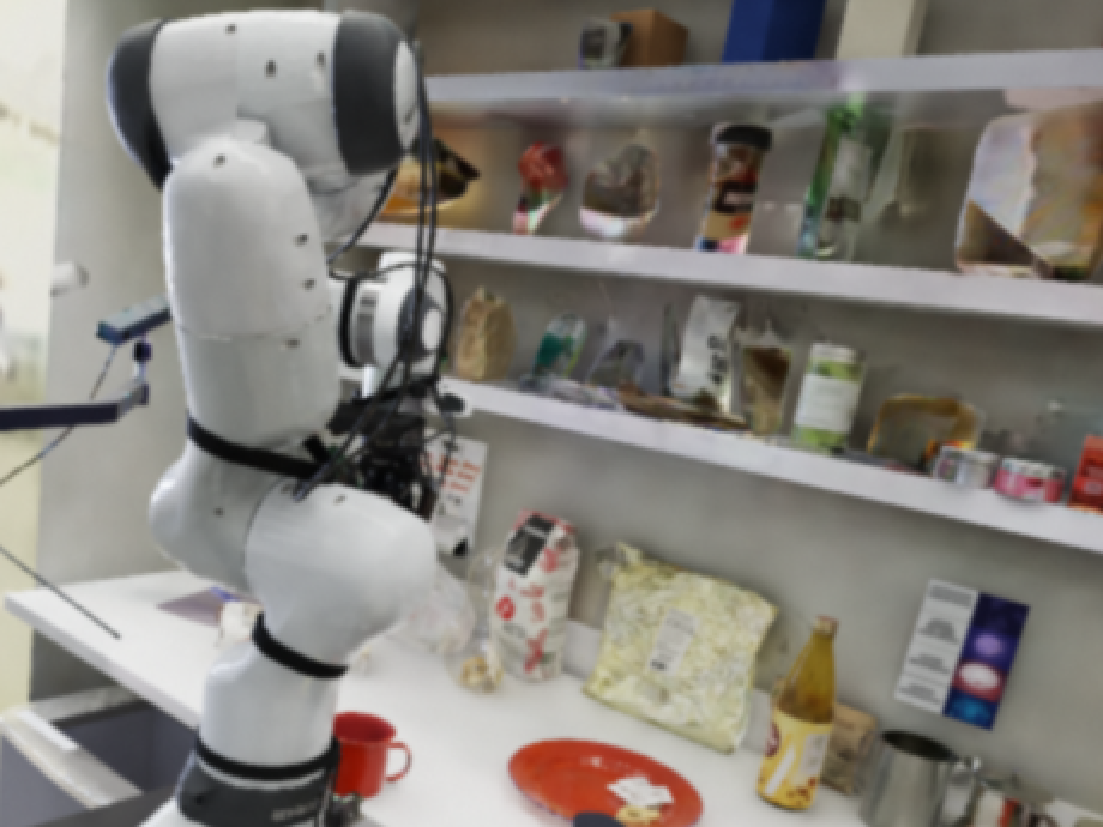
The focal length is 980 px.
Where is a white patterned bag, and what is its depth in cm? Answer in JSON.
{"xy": [545, 578], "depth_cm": 164.6}
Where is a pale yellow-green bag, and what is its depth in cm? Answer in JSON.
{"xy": [667, 614], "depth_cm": 159.2}
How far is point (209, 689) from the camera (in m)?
0.79
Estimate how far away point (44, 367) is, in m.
1.70
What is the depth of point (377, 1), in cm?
179.6
